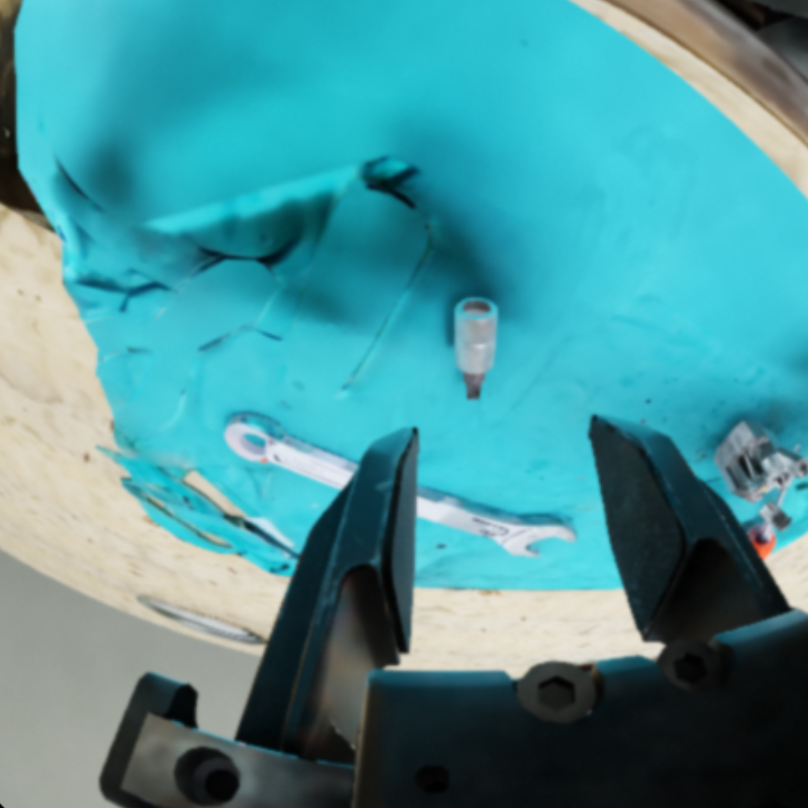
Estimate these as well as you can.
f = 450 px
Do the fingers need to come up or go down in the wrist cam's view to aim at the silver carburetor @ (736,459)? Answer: down
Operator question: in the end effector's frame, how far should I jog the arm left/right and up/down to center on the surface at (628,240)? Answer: right: 0.037m and up: 0.040m
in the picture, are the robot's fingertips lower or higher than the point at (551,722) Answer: higher
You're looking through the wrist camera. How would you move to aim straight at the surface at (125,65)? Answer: left: 0.099m and up: 0.097m
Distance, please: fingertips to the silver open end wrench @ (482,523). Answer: 0.111m
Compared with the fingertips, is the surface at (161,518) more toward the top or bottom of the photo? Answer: bottom
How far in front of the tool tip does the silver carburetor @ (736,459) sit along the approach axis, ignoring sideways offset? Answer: 0.042m
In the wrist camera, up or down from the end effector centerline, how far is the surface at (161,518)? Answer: down: 0.120m
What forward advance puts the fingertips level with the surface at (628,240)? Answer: 0.030m
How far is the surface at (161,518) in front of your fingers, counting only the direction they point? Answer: 0.070m
